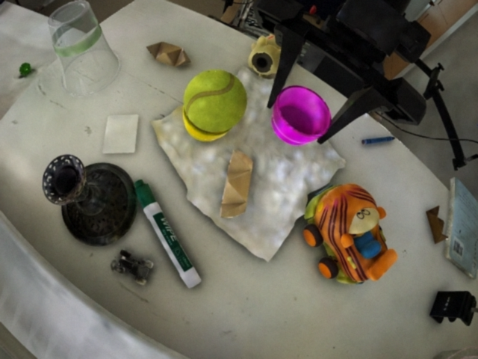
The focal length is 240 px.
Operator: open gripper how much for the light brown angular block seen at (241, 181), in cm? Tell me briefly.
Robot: About 2.4cm, judging by the image.
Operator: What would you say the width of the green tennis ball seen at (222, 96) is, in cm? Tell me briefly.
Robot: 6.0cm
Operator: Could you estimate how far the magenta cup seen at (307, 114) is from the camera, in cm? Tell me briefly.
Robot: 24.7cm from the camera.
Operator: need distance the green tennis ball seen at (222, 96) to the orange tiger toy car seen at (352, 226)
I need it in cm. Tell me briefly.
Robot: I'd say 17.7cm.
